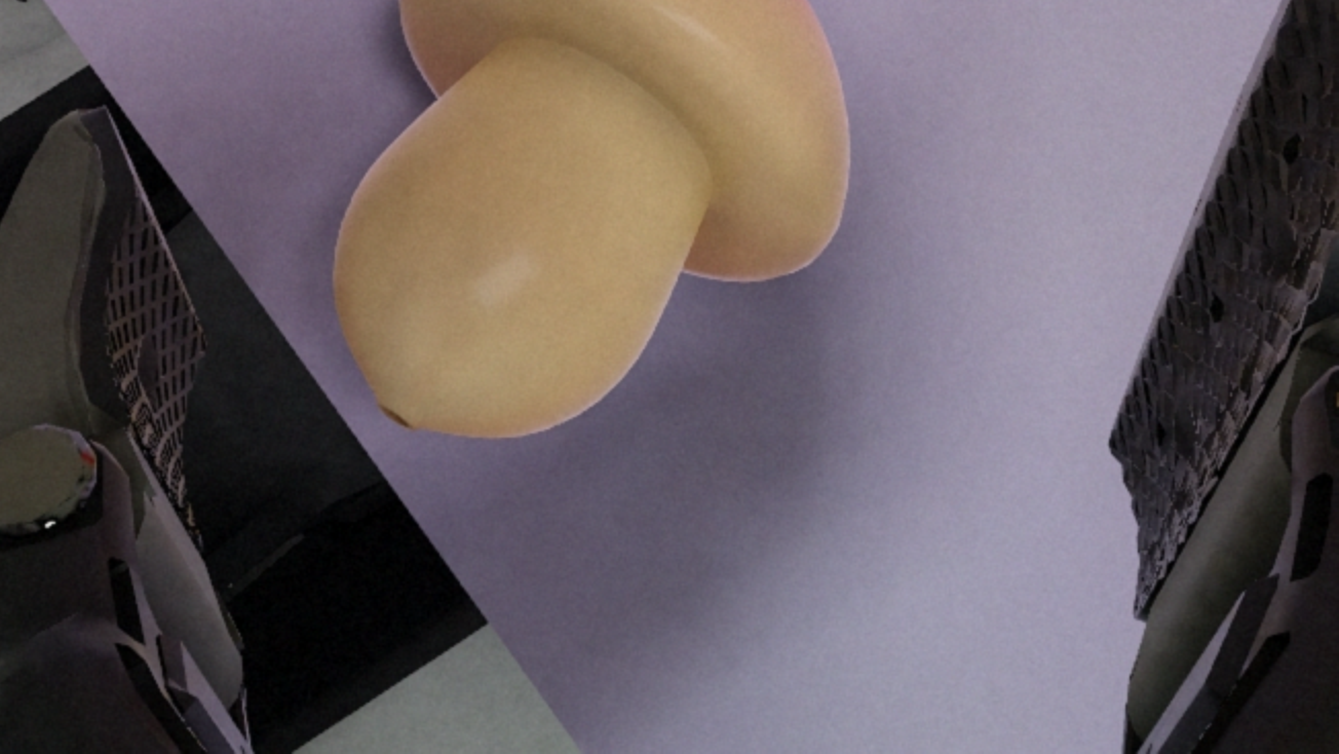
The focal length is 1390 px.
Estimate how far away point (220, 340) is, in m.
0.716
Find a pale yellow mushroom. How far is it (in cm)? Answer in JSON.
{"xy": [705, 122], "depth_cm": 16.8}
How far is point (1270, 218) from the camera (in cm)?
10.0
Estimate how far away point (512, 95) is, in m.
0.168
